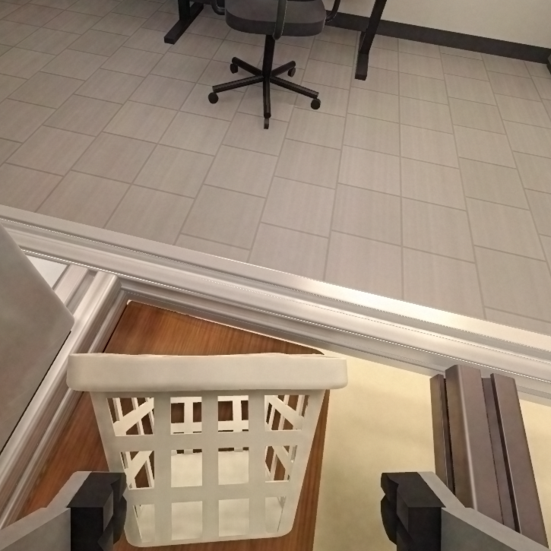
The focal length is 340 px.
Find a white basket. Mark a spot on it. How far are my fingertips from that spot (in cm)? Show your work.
Where the fingertips would meet: at (253, 490), depth ≈ 10.6 cm
White basket: at (212, 503), depth ≈ 12.3 cm
Forward = object depth − fingertip depth = 12.3 − 10.6 = 1.7 cm
Right of the fingertips ≈ -1.4 cm
Down from the fingertips ≈ 1.6 cm
Straight-line distance = √(forward² + right² + down²) = √(1.7² + (-1.4)² + 1.6²) = 2.7 cm
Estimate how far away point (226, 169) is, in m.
1.662
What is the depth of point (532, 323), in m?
1.286
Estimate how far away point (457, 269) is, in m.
1.407
